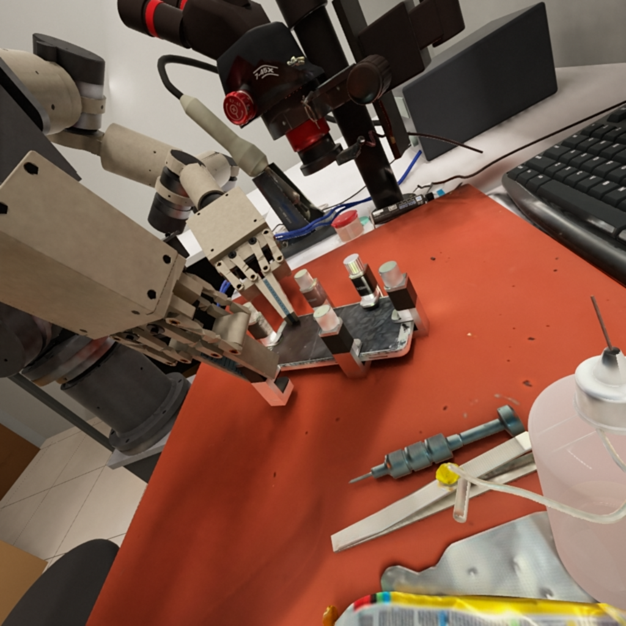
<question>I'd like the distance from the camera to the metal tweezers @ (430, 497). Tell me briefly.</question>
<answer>Depth: 17.9 centimeters.</answer>
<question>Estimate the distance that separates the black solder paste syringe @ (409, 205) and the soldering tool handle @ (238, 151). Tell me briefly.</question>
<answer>Close to 28.7 centimeters.</answer>
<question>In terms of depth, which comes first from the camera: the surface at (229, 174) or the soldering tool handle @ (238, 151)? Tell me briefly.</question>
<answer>the soldering tool handle @ (238, 151)</answer>
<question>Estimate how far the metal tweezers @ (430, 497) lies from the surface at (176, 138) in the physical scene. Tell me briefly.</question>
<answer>About 169.1 centimeters.</answer>
